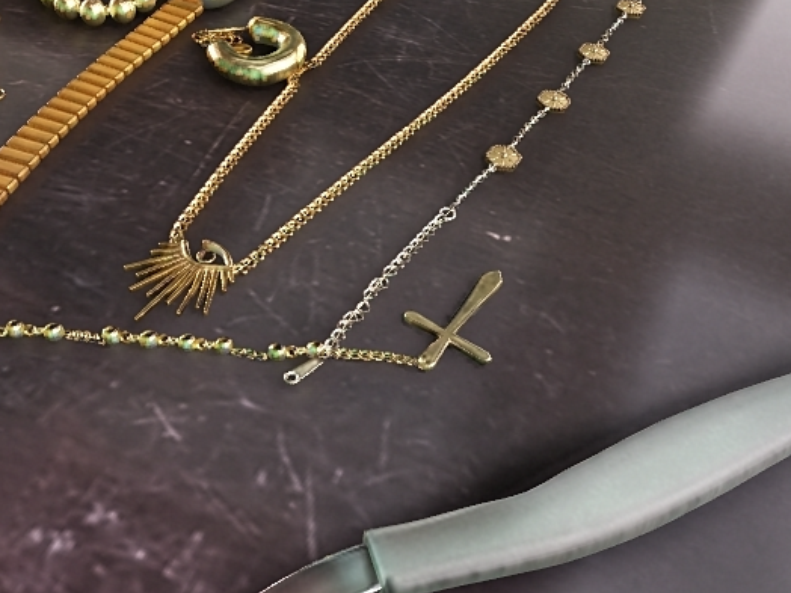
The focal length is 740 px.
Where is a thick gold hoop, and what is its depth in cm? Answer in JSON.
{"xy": [231, 53], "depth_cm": 18.5}
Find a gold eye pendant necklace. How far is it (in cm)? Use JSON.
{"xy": [186, 269], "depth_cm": 15.1}
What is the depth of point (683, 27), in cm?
21.2
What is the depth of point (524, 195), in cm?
17.0
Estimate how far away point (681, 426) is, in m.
0.126
